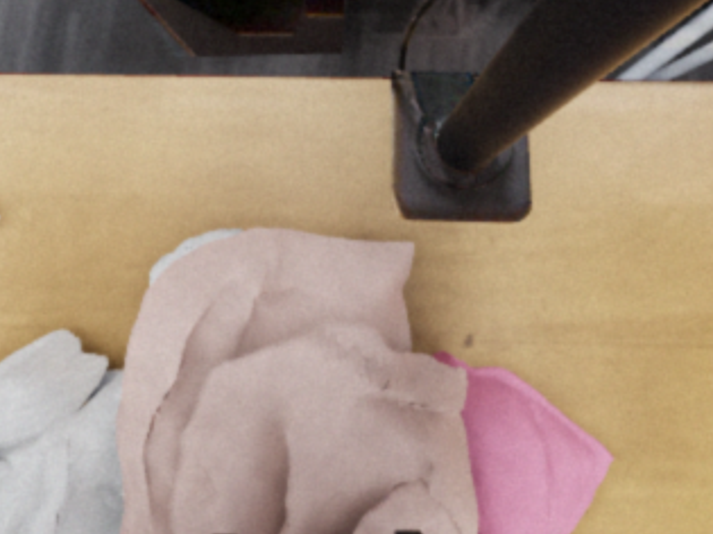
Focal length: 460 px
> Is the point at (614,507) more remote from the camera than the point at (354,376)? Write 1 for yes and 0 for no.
1
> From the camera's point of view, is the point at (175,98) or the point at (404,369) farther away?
The point at (175,98)
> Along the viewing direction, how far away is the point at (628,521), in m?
0.265 m
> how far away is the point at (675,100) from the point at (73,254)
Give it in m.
0.356 m
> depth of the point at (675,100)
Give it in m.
0.277 m
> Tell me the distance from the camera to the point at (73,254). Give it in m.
0.247 m
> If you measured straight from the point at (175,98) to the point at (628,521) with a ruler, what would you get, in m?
0.336 m
